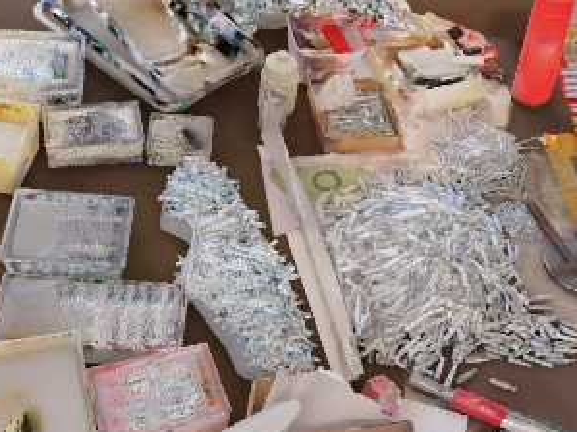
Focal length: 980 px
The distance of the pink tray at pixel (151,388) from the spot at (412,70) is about 0.98 metres.
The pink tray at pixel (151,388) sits 1.48 metres from the camera.
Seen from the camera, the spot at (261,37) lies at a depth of 2.21 metres.
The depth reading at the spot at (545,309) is 1.75 metres.
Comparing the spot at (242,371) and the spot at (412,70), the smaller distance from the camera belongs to the spot at (242,371).
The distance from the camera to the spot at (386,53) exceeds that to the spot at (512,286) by 0.40 metres.
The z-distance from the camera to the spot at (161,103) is 1.94 metres.
